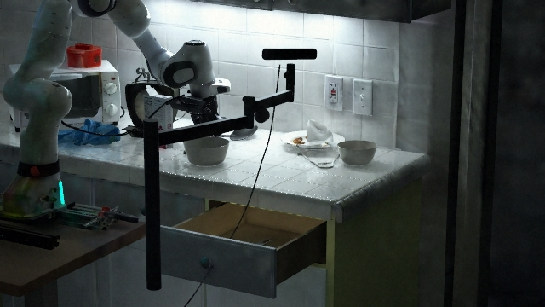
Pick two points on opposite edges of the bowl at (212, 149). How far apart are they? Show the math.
Real span ≈ 12.9 cm
Edge pixels: (186, 154), (228, 149)
Apparent span = √((228 − 186)² + (154 − 149)²) = 42 px
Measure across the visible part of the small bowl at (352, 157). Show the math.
Real span ≈ 11.3 cm
Edge pixels: (338, 153), (375, 153)
Apparent span = 375 − 338 = 37 px
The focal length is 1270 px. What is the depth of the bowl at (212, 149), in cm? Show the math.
Distance from the camera = focal length × real span ÷ apparent span = 1270 × 12.9 ÷ 42 = 390.1 cm
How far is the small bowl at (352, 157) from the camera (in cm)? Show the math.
Distance from the camera = focal length × real span ÷ apparent span = 1270 × 11.3 ÷ 37 = 387.9 cm
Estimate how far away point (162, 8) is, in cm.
447.1
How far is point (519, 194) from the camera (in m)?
5.33
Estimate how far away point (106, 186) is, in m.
3.97
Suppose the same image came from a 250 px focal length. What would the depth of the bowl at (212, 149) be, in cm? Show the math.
Distance from the camera = focal length × real span ÷ apparent span = 250 × 12.9 ÷ 42 = 76.8 cm
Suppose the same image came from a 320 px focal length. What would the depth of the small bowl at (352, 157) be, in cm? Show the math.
Distance from the camera = focal length × real span ÷ apparent span = 320 × 11.3 ÷ 37 = 97.7 cm
